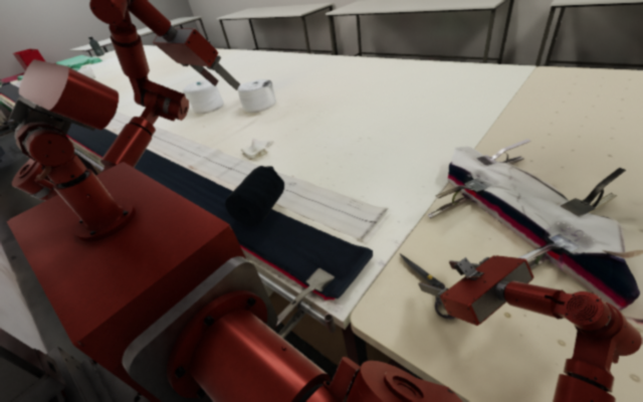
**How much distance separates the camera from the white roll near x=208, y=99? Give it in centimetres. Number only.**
188.0

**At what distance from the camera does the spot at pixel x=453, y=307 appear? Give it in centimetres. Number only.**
58.1

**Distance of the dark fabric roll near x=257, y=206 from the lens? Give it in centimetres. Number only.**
91.7

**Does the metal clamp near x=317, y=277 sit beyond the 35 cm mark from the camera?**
Yes.

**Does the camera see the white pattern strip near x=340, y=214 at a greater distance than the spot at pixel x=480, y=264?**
Yes.

